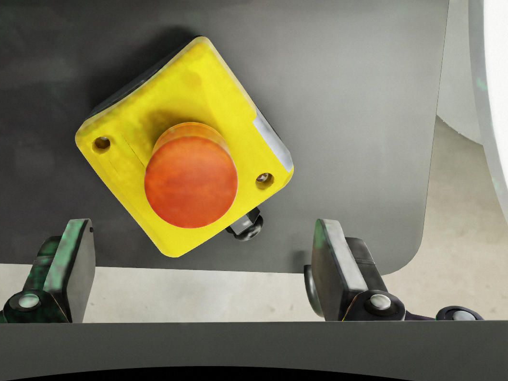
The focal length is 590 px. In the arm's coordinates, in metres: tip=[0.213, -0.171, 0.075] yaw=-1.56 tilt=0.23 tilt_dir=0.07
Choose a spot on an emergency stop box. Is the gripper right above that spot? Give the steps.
Emergency stop box: pixel (171, 157)
Going straight down, the gripper lands at: (204, 203)
Gap right in the image ≈ -0.013 m
Gap up in the image ≈ 0.018 m
Image right, in the arm's axes = (cos(yaw), sin(yaw)) = (cos(-1.56), sin(-1.56)) = (0.011, -1.000)
Image up, in the arm's axes = (-sin(yaw), cos(yaw)) = (1.000, 0.011)
Move = gap right × image right + gap up × image up = -0.013 × (0.011, -1.000) + 0.018 × (1.000, 0.011) = (0.018, 0.013) m
New position = tip + move = (0.213, -0.171) + (0.018, 0.013) = (0.231, -0.158) m
Distance to move = √(0.018² + 0.013²) = 0.022 m
Lined up (within 0.02 m)? 0.022 ≥ 0.02, so no
